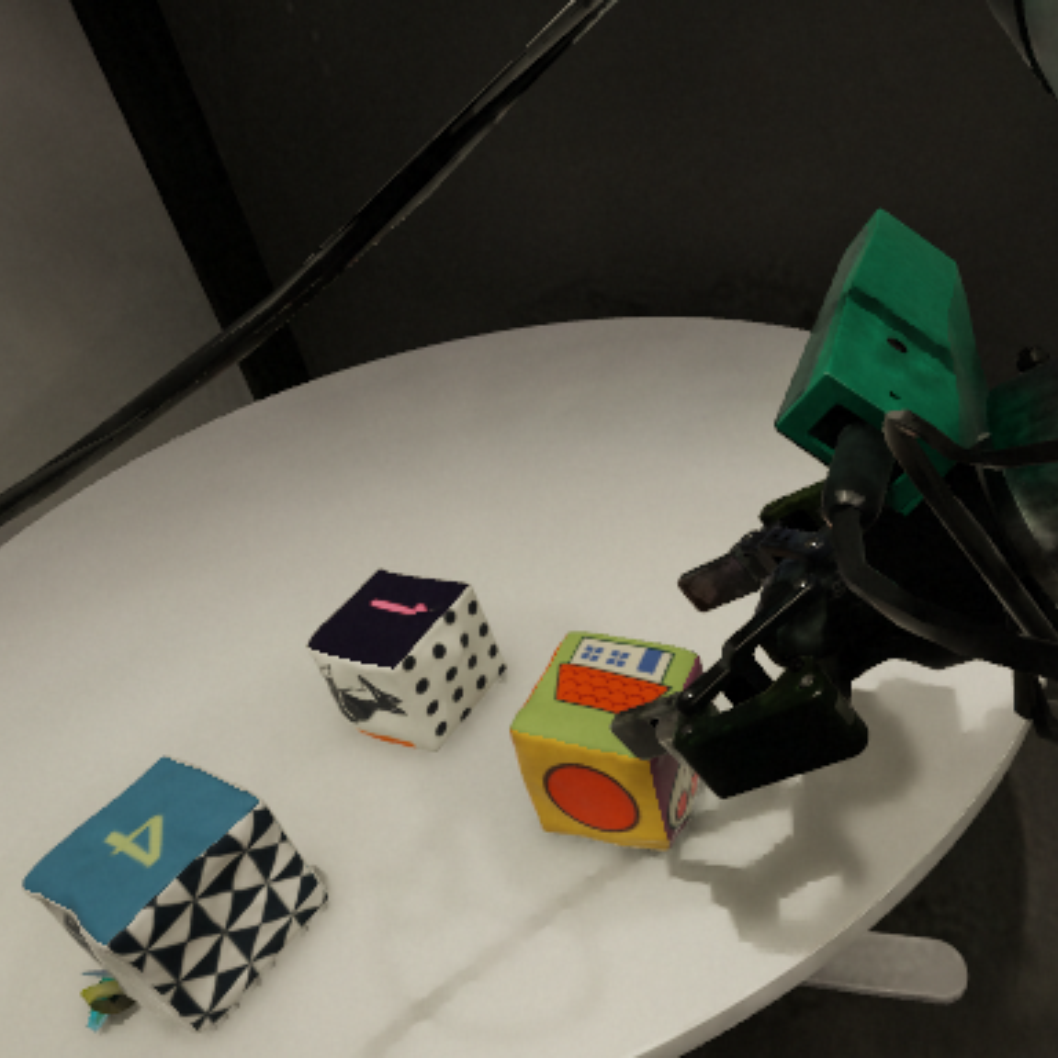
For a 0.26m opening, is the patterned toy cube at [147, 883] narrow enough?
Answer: Yes
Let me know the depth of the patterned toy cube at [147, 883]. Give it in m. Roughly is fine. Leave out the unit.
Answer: 0.33
